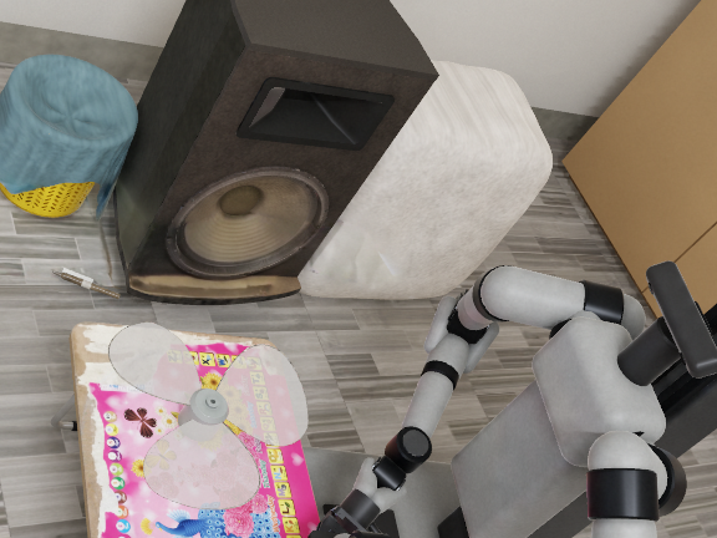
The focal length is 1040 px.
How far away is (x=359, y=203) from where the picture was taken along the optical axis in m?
2.267

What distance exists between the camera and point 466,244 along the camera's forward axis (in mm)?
2524

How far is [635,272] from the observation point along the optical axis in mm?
3202

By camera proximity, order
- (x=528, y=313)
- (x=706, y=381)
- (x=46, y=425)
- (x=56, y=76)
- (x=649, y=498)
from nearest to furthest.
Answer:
1. (x=649, y=498)
2. (x=706, y=381)
3. (x=528, y=313)
4. (x=46, y=425)
5. (x=56, y=76)

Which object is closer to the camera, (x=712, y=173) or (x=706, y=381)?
(x=706, y=381)

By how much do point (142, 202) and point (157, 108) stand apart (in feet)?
0.639

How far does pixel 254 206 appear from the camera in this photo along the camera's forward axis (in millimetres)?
2222

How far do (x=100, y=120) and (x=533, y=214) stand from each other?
1518mm

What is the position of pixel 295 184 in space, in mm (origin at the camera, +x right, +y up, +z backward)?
(-130, 174, -2144)

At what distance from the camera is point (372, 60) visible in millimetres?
1921

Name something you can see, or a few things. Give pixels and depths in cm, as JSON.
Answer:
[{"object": "grey fan blade", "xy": [264, 385], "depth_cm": 179.8}, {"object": "dark grey speaker", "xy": [207, 141], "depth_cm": 192.2}]

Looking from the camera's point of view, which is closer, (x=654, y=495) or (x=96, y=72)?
(x=654, y=495)

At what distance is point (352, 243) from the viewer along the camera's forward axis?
2.360m

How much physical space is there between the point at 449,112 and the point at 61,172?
837mm

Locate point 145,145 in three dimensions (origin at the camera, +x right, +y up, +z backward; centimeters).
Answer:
(-44.7, 25.9, -216.0)

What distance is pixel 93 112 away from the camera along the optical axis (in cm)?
222.5

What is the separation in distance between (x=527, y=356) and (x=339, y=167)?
931 mm

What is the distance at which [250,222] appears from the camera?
2258 millimetres
